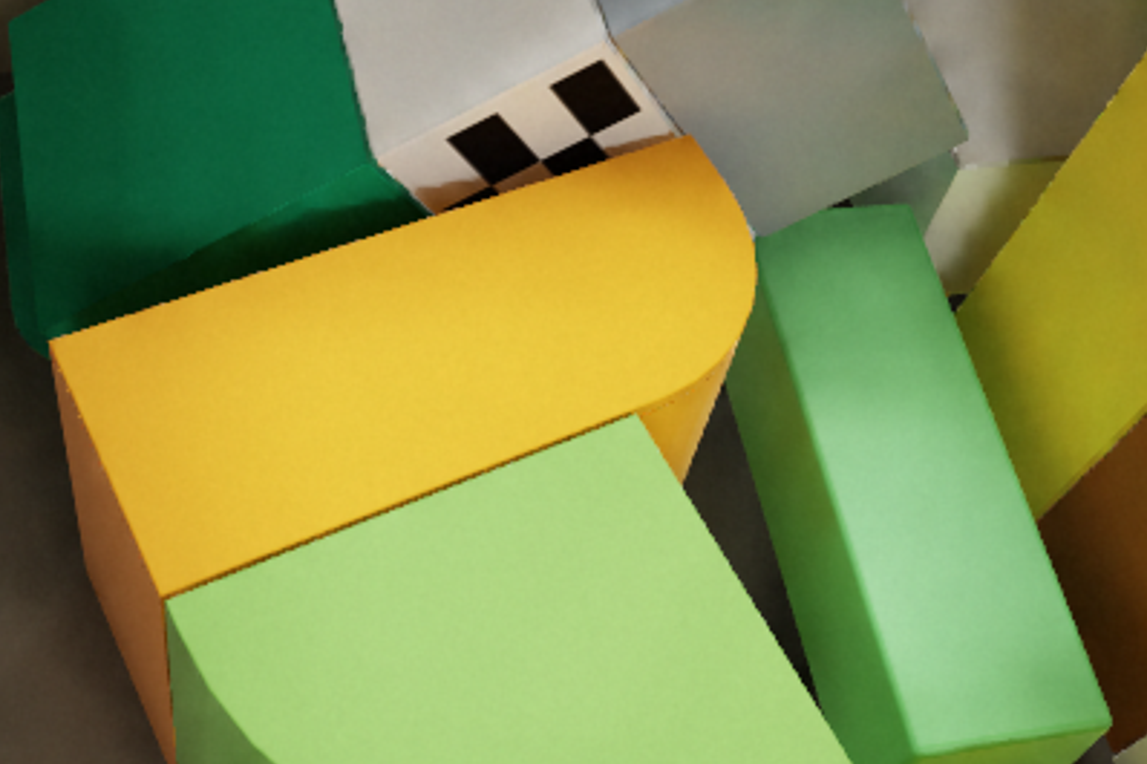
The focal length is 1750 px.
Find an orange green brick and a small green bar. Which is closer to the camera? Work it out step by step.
Orange green brick: pixel (505, 736), depth ≈ 9.9 cm
Small green bar: pixel (958, 655), depth ≈ 12.6 cm
Depths: 9.9 < 12.6
Closer: orange green brick
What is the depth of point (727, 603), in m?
0.107
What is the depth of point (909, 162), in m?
0.142
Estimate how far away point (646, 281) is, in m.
0.121
